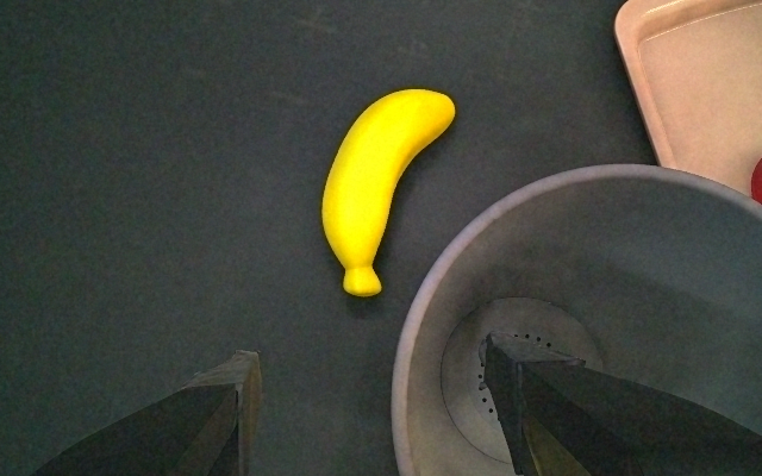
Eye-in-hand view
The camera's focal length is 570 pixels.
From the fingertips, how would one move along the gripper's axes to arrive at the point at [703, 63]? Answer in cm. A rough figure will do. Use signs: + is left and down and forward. [-17, -5, +15]
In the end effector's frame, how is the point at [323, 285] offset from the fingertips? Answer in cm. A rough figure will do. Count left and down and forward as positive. [+2, +4, +10]
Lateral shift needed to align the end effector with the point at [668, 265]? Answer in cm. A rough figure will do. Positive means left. -10
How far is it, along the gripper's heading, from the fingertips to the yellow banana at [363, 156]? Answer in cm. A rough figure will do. 10
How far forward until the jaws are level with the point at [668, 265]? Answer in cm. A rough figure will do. 4
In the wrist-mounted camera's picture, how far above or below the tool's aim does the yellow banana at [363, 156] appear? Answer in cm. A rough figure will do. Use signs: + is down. -2
